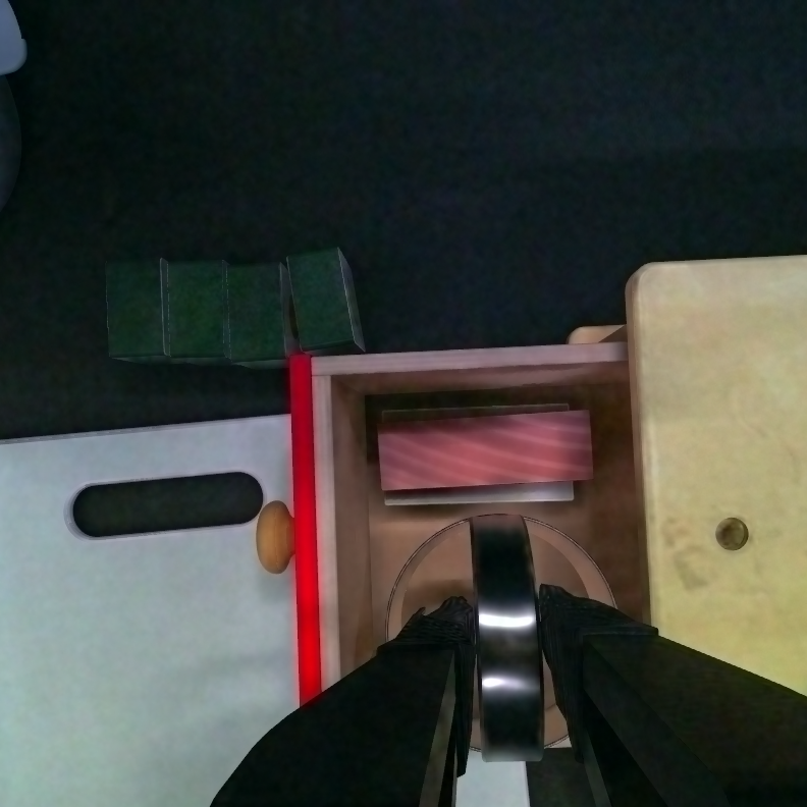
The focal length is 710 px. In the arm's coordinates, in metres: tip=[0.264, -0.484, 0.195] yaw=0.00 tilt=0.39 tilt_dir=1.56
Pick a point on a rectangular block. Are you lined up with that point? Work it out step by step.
Rectangular block: pixel (510, 438)
Where the gripper would land: (473, 521)
Error right in the image: about 0.014 m
Error up in the image: about 0.033 m
Image right, in the arm's axes = (cos(yaw), sin(yaw)) = (cos(0.00), sin(0.00)) = (1.000, 0.000)
Image up, in the arm's axes = (-sin(yaw), cos(yaw)) = (0.000, 1.000)
Move = error right * image right + error up * image up = 0.014 * (1.000, 0.000) + 0.033 * (0.000, 1.000) = (0.014, 0.033) m
Goal = tip + move = (0.264, -0.484) + (0.014, 0.033) = (0.278, -0.451) m
Distance to move = sqrt(0.014^2 + 0.033^2) = 0.036 m
Lined up (within 0.02 m)? 0.036 >= 0.02, so no
